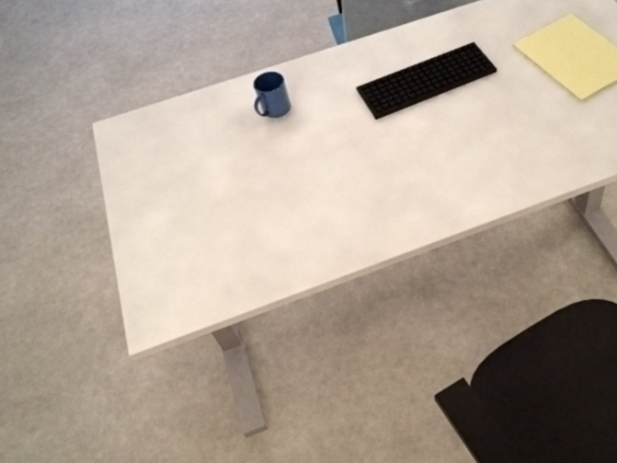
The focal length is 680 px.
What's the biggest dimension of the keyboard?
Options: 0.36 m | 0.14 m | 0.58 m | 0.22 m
0.36 m
